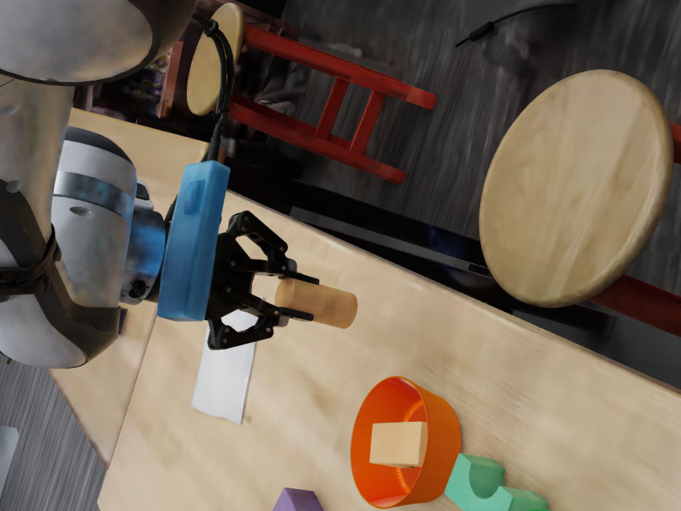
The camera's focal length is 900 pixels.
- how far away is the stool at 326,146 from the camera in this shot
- 2.73 m
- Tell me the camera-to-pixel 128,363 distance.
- 1.61 m
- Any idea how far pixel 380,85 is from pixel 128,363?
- 1.42 m
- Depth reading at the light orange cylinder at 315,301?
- 0.89 m
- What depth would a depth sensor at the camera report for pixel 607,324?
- 1.97 m
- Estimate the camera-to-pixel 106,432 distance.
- 1.62 m
